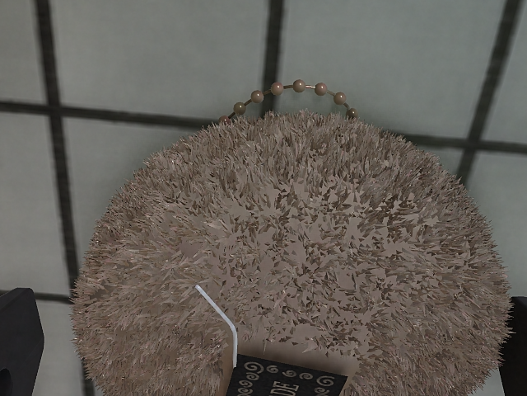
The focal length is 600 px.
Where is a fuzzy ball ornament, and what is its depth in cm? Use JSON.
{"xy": [192, 262], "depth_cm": 8.6}
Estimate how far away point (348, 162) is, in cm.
9.0
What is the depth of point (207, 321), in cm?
8.4
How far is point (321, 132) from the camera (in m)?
0.097
